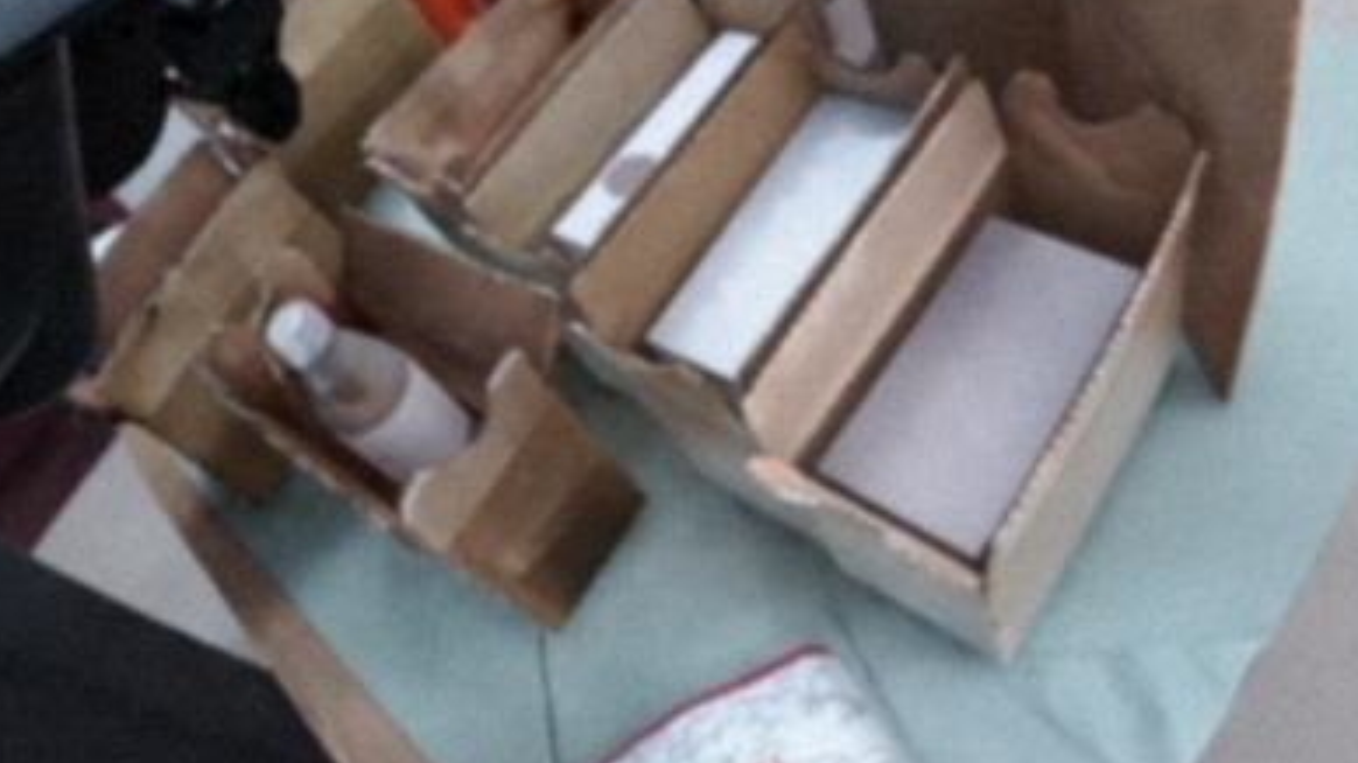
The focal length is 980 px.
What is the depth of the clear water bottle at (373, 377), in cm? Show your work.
Real span ≈ 5.9 cm
Opposite edges: (329, 428), (398, 350)
Apparent span = √((398 − 329)² + (428 − 350)²) = 104 px
Depth = focal length × real span / apparent span = 980 × 5.9 / 104 = 55.6 cm
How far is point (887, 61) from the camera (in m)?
0.70
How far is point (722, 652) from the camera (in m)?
0.54
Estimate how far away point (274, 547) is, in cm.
70.5
